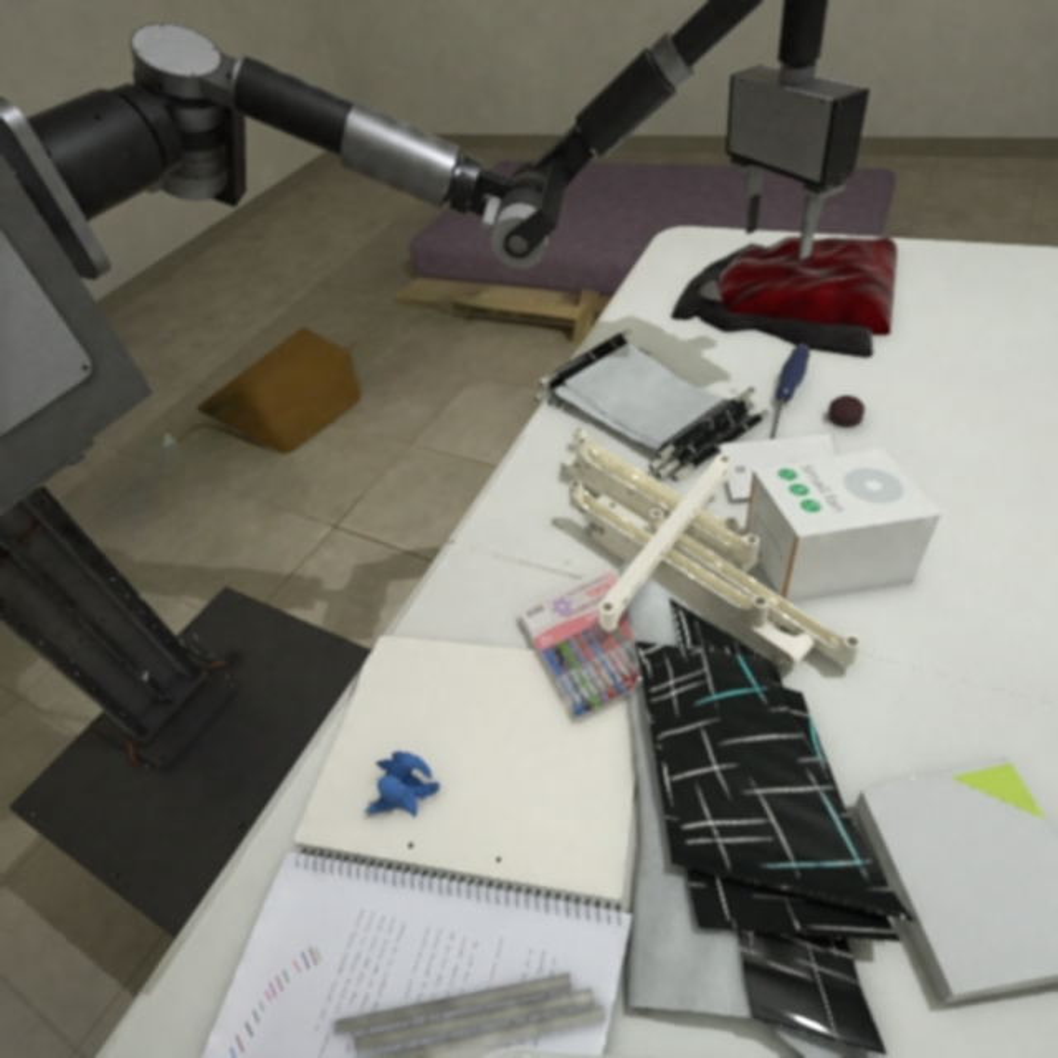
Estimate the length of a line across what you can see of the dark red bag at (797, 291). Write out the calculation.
Physical size ≈ 32.0 cm
Opposite edges: (687, 282), (894, 299)
Size in pixels = √((894 − 687)² + (299 − 282)²) = 208 px
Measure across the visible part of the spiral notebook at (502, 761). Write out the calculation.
Physical size ≈ 29.4 cm
Opposite edges: (339, 733), (632, 785)
Size in pixels = √((632 − 339)² + (785 − 733)²) = 298 px
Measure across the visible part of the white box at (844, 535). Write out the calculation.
Physical size ≈ 14.3 cm
Opposite edges: (832, 456), (853, 591)
Size in pixels = √((853 − 832)² + (591 − 456)²) = 137 px
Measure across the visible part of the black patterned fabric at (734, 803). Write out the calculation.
Physical size ≈ 14.8 cm
Opposite edges: (668, 843), (816, 756)
Size in pixels = √((816 − 668)² + (843 − 756)²) = 172 px
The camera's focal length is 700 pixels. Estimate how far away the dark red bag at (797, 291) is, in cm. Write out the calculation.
Depth = focal length × physical size / size in pixels = 700 × 32.0 / 208 = 107.7 cm
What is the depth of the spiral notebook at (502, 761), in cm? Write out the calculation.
Depth = focal length × physical size / size in pixels = 700 × 29.4 / 298 = 69.1 cm
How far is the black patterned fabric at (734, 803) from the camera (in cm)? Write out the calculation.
Depth = focal length × physical size / size in pixels = 700 × 14.8 / 172 = 60.2 cm
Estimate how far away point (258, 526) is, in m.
2.104
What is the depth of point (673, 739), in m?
0.618
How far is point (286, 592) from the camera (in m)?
1.903
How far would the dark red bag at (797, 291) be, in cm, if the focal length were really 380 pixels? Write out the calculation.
Depth = focal length × physical size / size in pixels = 380 × 32.0 / 208 = 58.5 cm
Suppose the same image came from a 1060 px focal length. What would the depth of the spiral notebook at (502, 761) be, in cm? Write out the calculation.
Depth = focal length × physical size / size in pixels = 1060 × 29.4 / 298 = 104.6 cm
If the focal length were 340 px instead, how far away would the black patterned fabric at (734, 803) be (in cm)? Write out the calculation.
Depth = focal length × physical size / size in pixels = 340 × 14.8 / 172 = 29.3 cm
